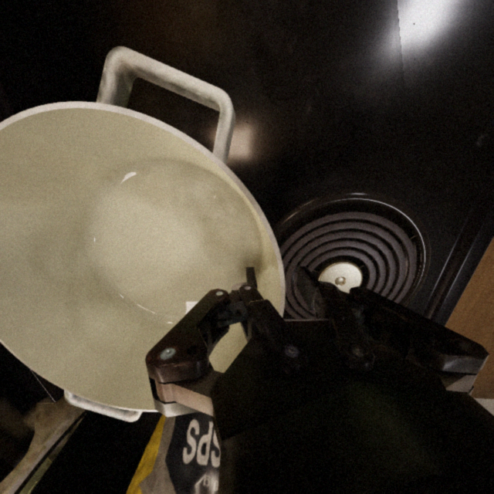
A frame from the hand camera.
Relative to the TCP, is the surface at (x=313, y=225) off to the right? Yes
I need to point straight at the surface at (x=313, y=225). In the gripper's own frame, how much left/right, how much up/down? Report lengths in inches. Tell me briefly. It's 2.1 inches to the right and 1.5 inches up.
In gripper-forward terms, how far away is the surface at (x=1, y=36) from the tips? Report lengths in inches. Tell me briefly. The surface at (x=1, y=36): 2.9 inches.
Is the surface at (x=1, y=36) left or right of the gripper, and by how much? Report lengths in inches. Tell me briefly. It's 10.2 inches to the left.
